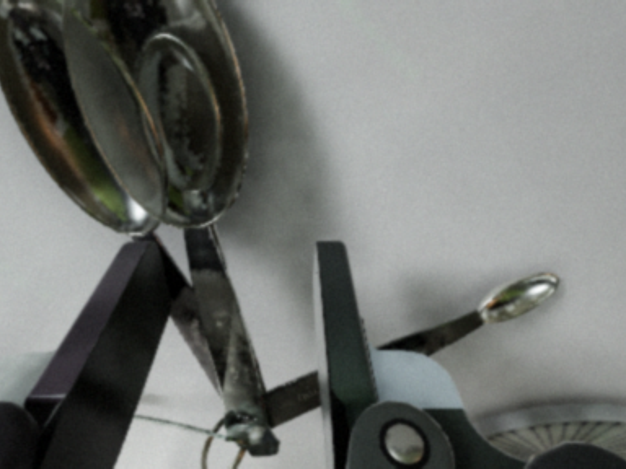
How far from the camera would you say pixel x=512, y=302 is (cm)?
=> 11 centimetres.
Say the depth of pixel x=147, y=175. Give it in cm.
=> 8 centimetres.
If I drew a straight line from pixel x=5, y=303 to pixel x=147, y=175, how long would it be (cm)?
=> 10 centimetres.
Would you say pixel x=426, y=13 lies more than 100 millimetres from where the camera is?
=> Nope.
